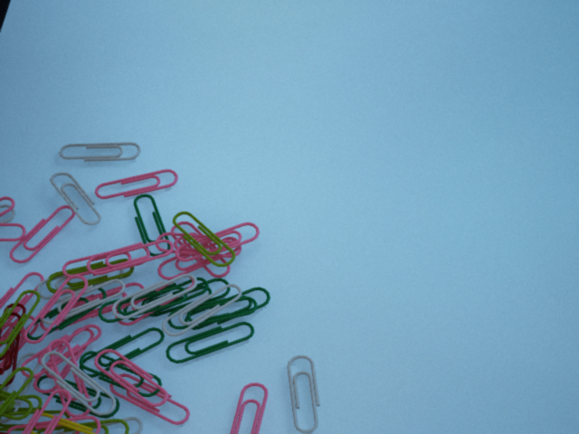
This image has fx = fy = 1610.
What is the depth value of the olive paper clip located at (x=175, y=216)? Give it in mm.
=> It's 523 mm away.
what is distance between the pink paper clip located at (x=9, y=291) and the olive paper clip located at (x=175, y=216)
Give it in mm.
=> roughly 59 mm
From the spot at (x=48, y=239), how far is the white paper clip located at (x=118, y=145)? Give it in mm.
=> Roughly 47 mm.
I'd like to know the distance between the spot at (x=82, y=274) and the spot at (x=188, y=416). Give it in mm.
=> They're about 64 mm apart.
